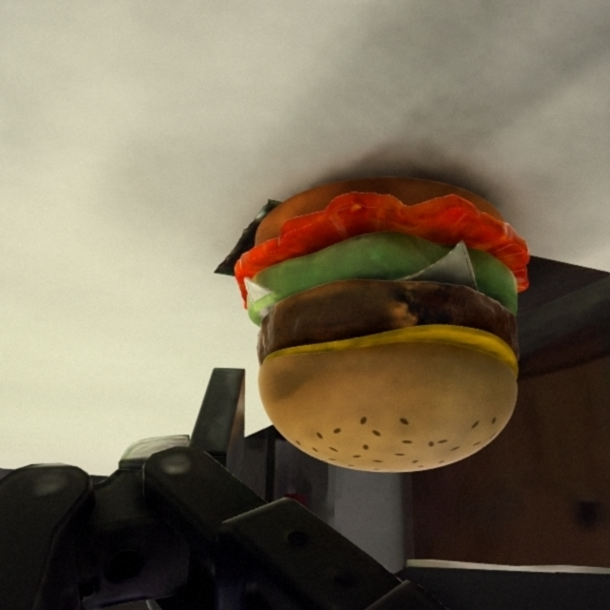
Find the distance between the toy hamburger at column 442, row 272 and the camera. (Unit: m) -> 0.160m
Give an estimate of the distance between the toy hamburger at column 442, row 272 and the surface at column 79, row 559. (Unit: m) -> 0.095m
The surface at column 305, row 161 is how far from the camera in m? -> 0.167m
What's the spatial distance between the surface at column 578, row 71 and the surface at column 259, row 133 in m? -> 0.065m
